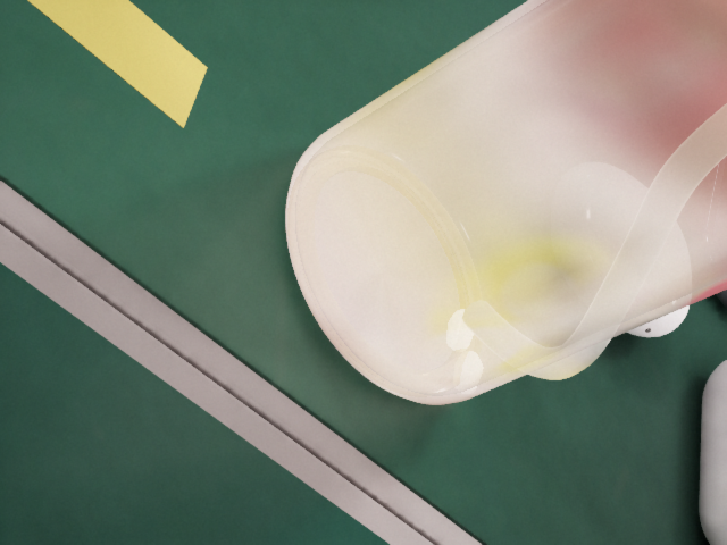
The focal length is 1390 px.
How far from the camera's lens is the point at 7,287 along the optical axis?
241mm

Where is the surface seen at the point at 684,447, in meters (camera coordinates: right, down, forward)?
(0.091, 0.050, 0.391)

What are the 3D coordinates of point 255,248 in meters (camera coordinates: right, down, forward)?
(-0.023, -0.005, 0.292)

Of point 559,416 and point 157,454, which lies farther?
point 559,416

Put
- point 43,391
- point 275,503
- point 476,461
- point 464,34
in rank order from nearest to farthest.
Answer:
1. point 43,391
2. point 275,503
3. point 476,461
4. point 464,34

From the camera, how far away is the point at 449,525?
305mm

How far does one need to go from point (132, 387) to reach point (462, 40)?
0.177m

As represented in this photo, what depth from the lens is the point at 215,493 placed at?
0.258 meters

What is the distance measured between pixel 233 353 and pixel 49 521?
0.195ft

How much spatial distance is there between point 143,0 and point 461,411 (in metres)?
0.117

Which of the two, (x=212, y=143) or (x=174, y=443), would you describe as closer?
(x=174, y=443)

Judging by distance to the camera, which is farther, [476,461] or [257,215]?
[476,461]

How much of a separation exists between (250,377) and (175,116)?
5.8 centimetres

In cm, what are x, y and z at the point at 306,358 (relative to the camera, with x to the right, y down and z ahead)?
(-1.2, 1.8, 29.0)

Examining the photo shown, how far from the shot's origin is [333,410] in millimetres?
290

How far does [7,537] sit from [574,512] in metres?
0.161

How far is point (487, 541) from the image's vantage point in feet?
1.019

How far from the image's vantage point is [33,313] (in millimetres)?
243

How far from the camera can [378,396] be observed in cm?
30.3

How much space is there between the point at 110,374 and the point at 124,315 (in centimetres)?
1.5

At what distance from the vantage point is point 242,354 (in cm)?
27.7

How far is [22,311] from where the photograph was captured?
242 mm

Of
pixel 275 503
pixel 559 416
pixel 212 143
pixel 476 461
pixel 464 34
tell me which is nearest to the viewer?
pixel 275 503
